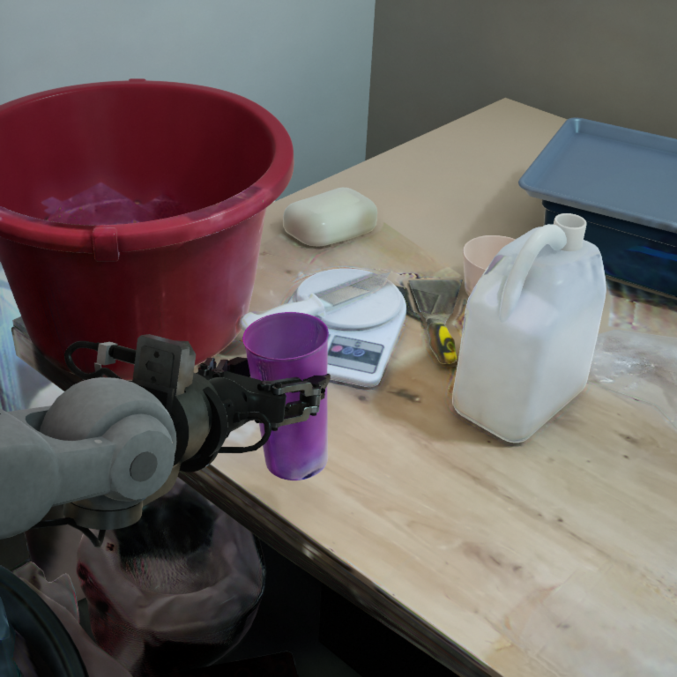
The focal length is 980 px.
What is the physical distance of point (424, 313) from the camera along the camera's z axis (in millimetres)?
1373

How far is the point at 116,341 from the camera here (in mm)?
1178

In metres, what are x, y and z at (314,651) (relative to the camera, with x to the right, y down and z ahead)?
(-0.049, 0.629, 1.975)

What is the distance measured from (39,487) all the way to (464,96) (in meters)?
1.71

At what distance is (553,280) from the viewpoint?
3.513 ft

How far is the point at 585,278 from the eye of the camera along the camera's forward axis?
3.635 feet

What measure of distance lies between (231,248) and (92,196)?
331 mm

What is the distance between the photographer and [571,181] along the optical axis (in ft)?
4.90

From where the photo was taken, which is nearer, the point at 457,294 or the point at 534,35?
the point at 457,294

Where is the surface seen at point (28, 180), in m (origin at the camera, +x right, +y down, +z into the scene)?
(-0.417, -0.213, 1.325)

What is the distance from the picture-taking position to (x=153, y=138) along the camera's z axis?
1391 millimetres

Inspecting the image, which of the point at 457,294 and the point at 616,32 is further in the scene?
the point at 616,32

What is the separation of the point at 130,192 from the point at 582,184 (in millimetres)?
672

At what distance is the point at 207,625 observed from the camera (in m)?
1.78

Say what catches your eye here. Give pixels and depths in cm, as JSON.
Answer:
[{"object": "blue-grey tray", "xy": [589, 150], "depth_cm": 158.8}, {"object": "translucent white plastic jug", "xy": [517, 297], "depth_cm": 107.7}, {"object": "off-white rounded block", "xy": [347, 219], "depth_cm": 152.3}, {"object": "white handled knife", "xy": [312, 307], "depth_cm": 129.2}]

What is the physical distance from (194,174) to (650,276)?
681mm

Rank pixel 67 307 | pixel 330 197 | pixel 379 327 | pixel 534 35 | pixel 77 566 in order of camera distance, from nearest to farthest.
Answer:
pixel 67 307 → pixel 379 327 → pixel 330 197 → pixel 77 566 → pixel 534 35

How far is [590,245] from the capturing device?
1.14 m
